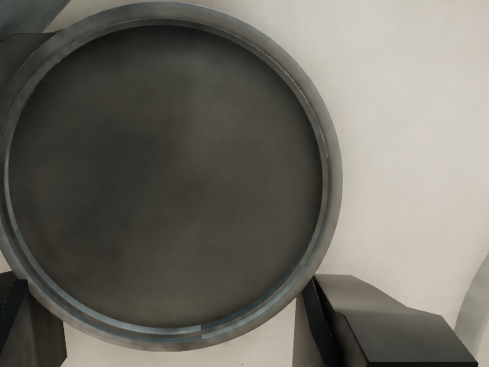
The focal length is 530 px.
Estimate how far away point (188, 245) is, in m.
0.10
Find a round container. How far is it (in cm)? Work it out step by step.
Position in the image: (200, 127)
Endpoints: (120, 6), (205, 348)
Size in pixels = √((205 − 120)² + (348 − 6)²) = 352 px
Actual size ≈ 6.5 cm
Depth = focal length × actual size / size in pixels = 530 × 6.5 / 352 = 9.8 cm
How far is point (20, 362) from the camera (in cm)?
9.2
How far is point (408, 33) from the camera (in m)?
0.12
